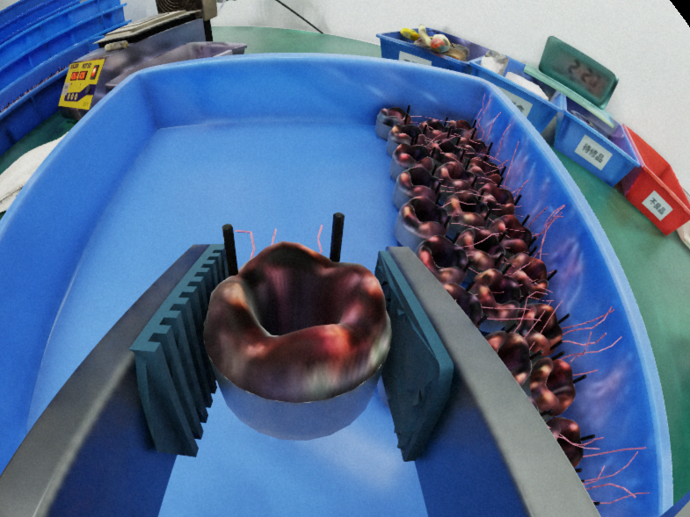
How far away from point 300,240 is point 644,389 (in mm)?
227

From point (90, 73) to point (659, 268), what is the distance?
0.802 metres

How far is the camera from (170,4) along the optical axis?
0.359 metres

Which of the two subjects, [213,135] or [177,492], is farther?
[213,135]

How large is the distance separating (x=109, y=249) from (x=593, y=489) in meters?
0.359

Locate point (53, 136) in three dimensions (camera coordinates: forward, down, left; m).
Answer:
(0.306, -0.204, 0.438)

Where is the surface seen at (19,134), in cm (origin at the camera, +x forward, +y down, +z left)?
(30.3, -24.1, 55.8)

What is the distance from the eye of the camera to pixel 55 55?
46.1cm

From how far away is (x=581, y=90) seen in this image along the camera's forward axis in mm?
381

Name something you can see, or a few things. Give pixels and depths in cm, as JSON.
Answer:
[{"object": "copper coil", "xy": [313, 317], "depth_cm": 6.7}, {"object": "green clock", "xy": [574, 78], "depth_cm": 37.6}, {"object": "red bin", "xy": [647, 189], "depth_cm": 30.1}]

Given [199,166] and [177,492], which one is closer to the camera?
[177,492]

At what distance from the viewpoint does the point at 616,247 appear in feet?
0.870

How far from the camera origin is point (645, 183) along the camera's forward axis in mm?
299

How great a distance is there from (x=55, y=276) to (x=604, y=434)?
361mm

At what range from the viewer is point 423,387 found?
3.9 cm

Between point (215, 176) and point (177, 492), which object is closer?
point (177, 492)

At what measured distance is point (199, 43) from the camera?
36.7 centimetres

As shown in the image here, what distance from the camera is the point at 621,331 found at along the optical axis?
120mm
